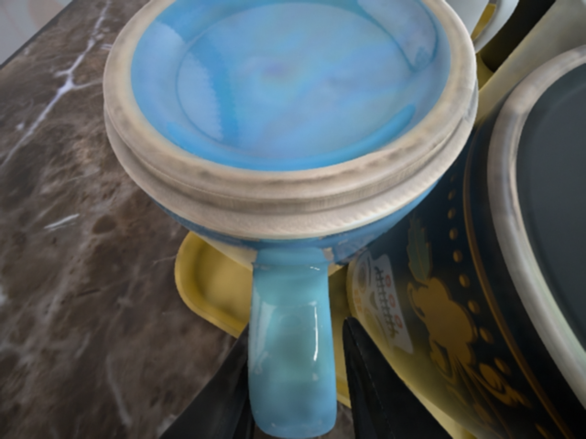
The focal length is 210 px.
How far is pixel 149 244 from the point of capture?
0.154 m

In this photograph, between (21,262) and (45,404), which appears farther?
(21,262)

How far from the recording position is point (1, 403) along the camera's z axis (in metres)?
0.122

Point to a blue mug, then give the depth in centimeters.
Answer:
[261,163], 3.7 centimeters

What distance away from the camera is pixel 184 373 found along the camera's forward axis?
124 mm

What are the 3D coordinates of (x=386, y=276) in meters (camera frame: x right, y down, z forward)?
(0.032, 0.019, 0.071)

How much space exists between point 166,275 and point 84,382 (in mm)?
71

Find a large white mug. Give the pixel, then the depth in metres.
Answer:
(497, 17), 0.128 metres

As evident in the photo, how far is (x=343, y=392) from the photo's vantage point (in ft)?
0.349

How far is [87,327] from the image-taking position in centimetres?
13.5

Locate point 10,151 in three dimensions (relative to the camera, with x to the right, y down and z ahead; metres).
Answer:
(-0.256, -0.062, 0.191)

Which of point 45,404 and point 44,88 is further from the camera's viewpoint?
point 44,88

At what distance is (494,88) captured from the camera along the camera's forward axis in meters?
0.159

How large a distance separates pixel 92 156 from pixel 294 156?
23.3cm

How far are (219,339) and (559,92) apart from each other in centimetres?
16.7

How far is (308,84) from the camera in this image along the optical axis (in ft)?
0.161

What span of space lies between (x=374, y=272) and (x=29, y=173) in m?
0.284

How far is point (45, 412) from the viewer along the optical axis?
0.394 feet

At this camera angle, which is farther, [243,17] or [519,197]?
[243,17]
